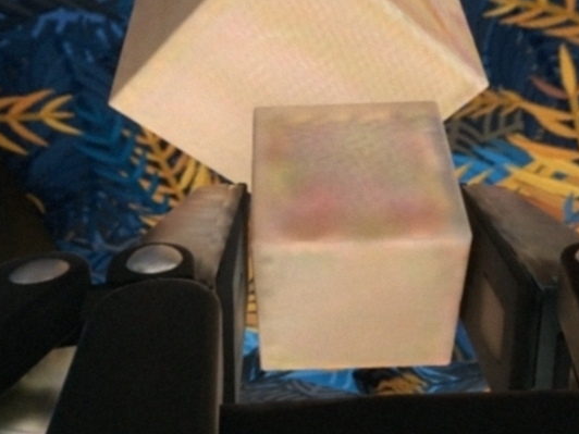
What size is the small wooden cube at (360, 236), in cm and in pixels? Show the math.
Physical size ≈ 4.1 cm
Edge pixels: (356, 103), (365, 367)
Size in the image = √((365 − 356)² + (367 − 103)²) = 264 px
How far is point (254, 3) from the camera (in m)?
0.162
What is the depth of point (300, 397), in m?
0.353
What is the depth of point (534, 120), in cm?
25.7
